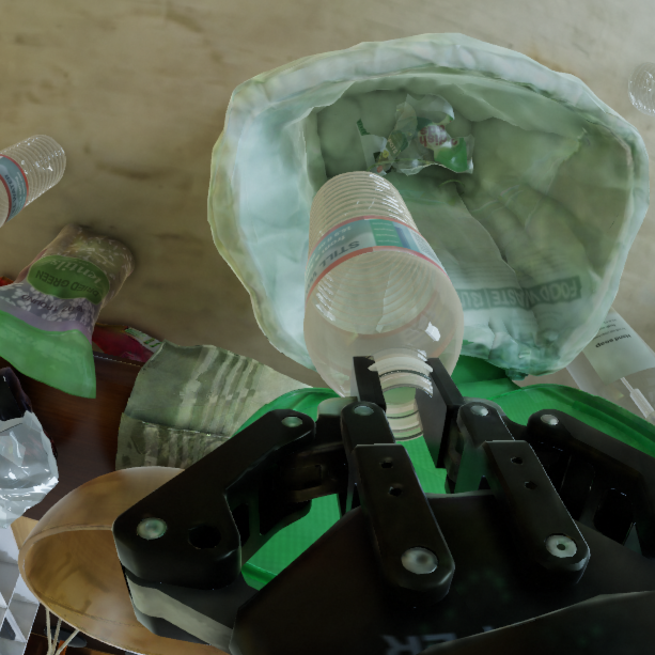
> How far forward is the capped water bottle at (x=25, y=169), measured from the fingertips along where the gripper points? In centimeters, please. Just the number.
25.5
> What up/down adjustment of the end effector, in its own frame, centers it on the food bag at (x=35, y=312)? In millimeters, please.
down: 42
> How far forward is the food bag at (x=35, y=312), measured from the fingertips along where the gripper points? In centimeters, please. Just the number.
20.9
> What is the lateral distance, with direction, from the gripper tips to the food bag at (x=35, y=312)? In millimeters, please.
left: 255
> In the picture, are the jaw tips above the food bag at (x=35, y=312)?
no
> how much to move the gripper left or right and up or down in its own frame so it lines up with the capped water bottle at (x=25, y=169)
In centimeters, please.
left: 27.7, up: 7.7
